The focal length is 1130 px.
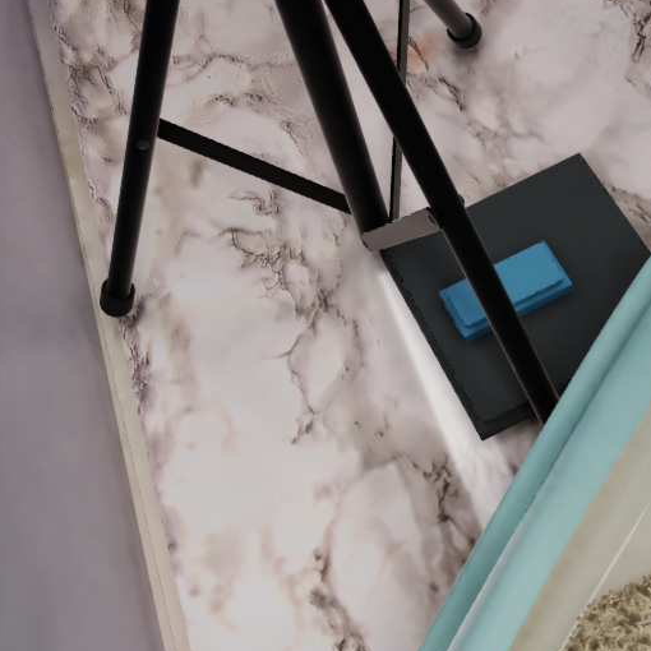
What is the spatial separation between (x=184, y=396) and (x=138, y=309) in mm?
67

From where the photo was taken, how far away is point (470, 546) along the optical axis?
55.8 centimetres

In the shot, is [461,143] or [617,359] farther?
[461,143]

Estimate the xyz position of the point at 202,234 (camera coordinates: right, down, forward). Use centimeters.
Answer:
(-7.4, -5.5, 68.5)

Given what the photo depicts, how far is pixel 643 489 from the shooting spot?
545 mm

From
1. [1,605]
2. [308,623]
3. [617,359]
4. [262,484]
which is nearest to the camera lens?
[1,605]

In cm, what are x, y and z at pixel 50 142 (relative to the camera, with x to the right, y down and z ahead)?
(-18.0, -12.0, 75.2)

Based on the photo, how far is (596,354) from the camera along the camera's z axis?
18.95 inches

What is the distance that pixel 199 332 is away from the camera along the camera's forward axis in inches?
25.70

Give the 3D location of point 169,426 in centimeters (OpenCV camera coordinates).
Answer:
(-8.6, 5.6, 62.8)

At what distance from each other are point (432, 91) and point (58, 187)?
0.799 feet

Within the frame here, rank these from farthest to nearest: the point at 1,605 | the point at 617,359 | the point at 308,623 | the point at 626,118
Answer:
the point at 626,118 → the point at 308,623 → the point at 617,359 → the point at 1,605

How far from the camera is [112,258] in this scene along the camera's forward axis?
2.044 ft

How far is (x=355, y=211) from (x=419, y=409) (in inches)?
4.36

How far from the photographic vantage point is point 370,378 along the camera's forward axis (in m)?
0.614

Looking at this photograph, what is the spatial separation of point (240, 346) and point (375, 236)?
0.106m

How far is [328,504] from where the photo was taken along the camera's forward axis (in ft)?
1.921

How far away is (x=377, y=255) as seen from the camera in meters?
0.651

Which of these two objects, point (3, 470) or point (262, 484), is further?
point (262, 484)

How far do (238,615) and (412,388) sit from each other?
149 millimetres

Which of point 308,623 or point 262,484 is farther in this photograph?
point 262,484

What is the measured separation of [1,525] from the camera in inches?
17.74

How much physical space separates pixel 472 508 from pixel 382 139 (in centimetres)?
24.2
